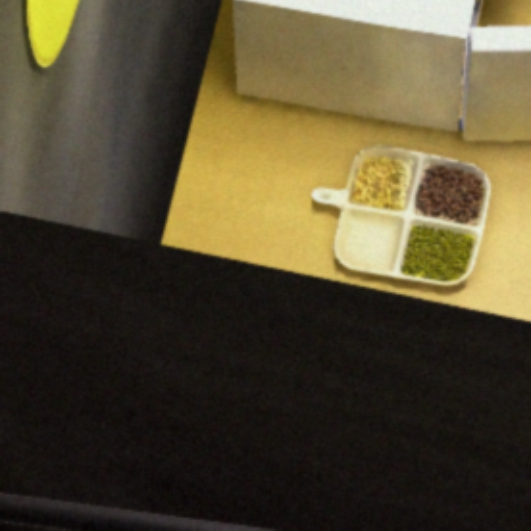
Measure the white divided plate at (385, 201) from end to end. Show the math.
Actual span ≈ 20.3 cm
Edge pixels: (311, 197), (483, 228)
Span in pixels = √((483 - 311)² + (228 - 197)²) = 175 px
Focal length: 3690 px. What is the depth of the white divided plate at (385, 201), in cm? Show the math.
Depth = focal length × actual span / span in pixels = 3690 × 20.3 / 175 = 428.0 cm
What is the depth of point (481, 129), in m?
4.314
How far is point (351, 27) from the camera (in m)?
4.156
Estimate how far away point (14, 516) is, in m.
2.812
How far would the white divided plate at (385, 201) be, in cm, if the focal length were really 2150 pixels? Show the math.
Depth = focal length × actual span / span in pixels = 2150 × 20.3 / 175 = 249.4 cm
